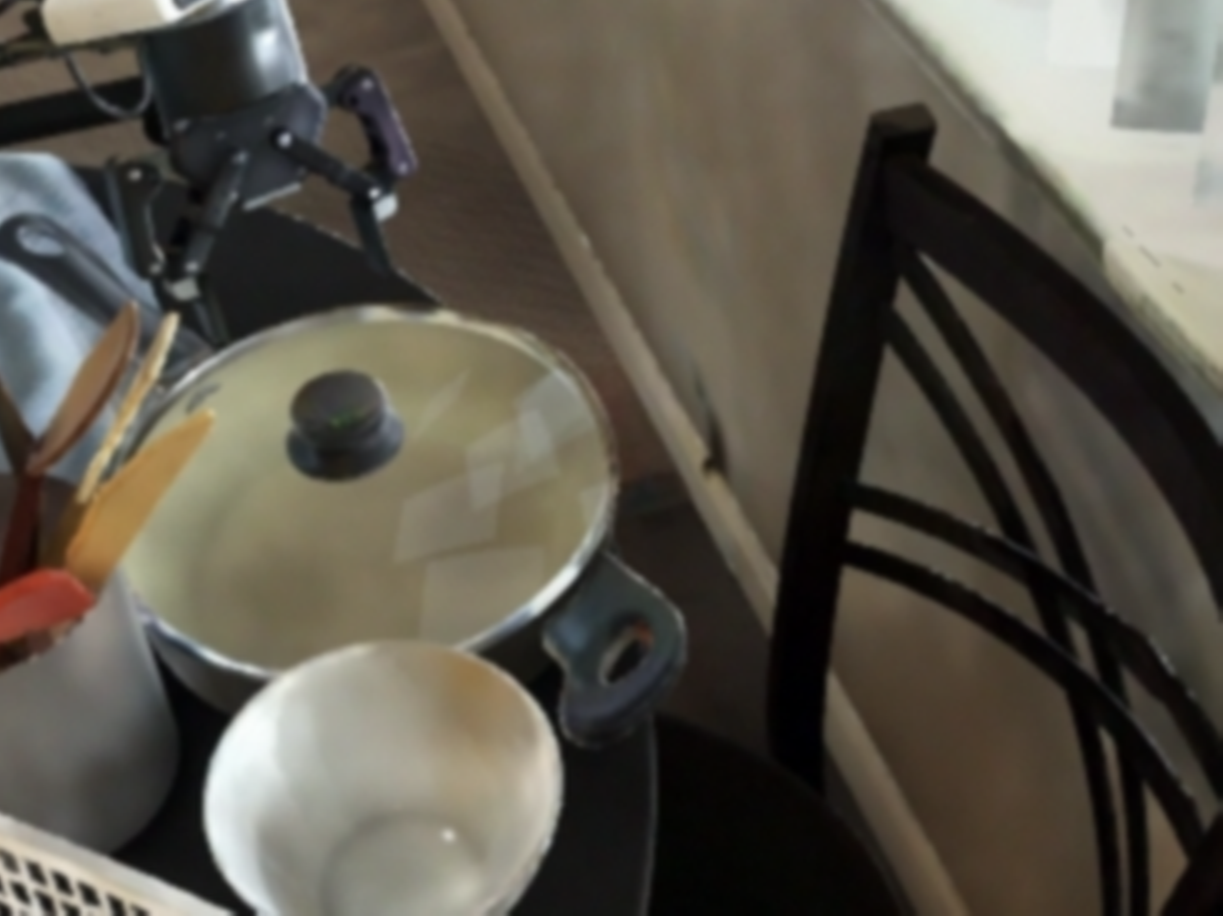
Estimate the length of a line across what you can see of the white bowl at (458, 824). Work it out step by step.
True size: about 15.7 cm
Opposite edges: (207, 777), (562, 777)
Size in the image = 562 - 207 = 355 px
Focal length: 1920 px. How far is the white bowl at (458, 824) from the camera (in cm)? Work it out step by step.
Depth = focal length * true size / size in the image = 1920 * 15.7 / 355 = 84.9 cm
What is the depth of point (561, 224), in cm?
237.7
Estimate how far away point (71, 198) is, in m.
1.352
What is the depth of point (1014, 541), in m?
1.073
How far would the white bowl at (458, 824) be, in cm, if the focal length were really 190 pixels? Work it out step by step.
Depth = focal length * true size / size in the image = 190 * 15.7 / 355 = 8.4 cm
